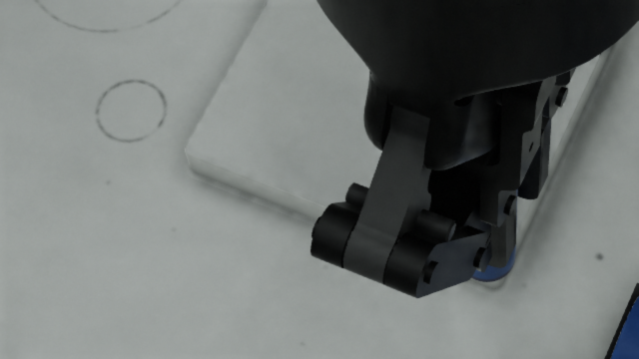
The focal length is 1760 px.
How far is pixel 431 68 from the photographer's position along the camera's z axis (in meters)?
0.332

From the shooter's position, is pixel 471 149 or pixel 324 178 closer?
pixel 471 149

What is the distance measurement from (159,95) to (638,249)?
6.31 inches

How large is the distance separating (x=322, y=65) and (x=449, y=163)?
20.0 cm

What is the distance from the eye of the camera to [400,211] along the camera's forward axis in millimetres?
359

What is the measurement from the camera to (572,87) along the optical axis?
0.541 metres

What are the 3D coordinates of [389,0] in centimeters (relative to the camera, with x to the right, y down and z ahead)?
(1.3, -3.2, 31.7)

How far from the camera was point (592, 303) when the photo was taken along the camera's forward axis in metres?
0.522

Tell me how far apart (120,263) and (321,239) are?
7.50 inches

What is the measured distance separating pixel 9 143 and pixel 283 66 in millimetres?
92

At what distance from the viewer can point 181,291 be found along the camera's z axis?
21.11 inches

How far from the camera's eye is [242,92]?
21.68 inches

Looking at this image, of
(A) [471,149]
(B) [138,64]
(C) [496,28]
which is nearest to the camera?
(C) [496,28]

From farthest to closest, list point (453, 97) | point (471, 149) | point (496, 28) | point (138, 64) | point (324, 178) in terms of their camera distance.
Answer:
point (138, 64), point (324, 178), point (471, 149), point (453, 97), point (496, 28)

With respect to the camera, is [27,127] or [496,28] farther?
[27,127]

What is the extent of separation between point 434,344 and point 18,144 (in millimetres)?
151

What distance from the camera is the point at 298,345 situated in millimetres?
525

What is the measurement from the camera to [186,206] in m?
0.549

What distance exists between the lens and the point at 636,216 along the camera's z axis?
0.534 metres

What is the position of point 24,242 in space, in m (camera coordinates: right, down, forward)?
(-0.092, 0.020, 0.549)

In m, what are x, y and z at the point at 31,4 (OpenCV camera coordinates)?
(-0.096, -0.059, 0.590)

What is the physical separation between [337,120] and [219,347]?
0.259ft

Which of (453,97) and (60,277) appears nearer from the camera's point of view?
(453,97)
